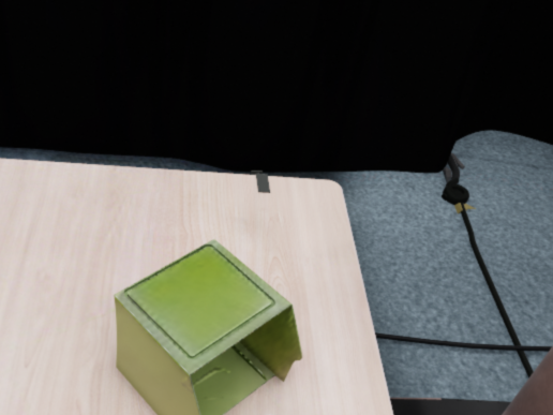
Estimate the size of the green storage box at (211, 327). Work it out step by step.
Real size ~ 18.6 cm
Edge pixels: (134, 388), (267, 284)
Size in the image = sqrt((267 - 134)**2 + (388 - 284)**2) = 169 px
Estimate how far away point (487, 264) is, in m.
1.858
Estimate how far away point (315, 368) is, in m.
0.785
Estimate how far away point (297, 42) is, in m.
1.751
